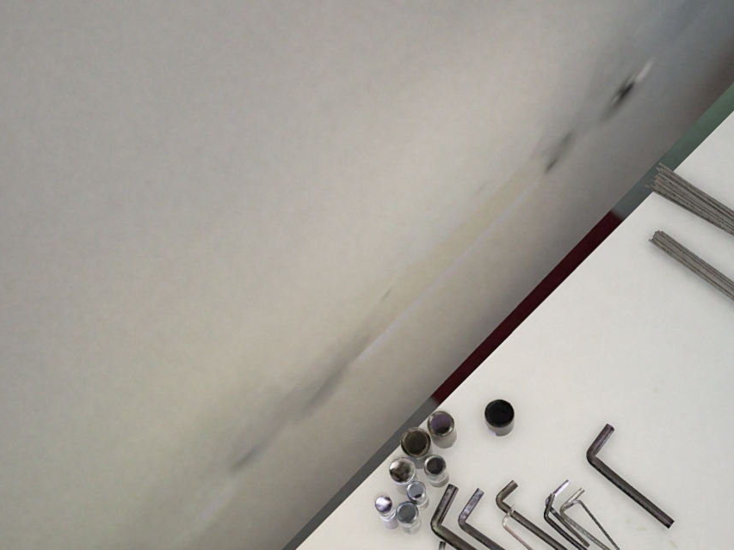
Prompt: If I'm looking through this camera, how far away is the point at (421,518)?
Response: 0.968 m

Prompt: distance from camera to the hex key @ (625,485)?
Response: 0.967 m

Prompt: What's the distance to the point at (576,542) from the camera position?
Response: 0.959 m

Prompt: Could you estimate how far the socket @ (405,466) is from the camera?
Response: 0.954 m

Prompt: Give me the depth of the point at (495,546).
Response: 0.962 m

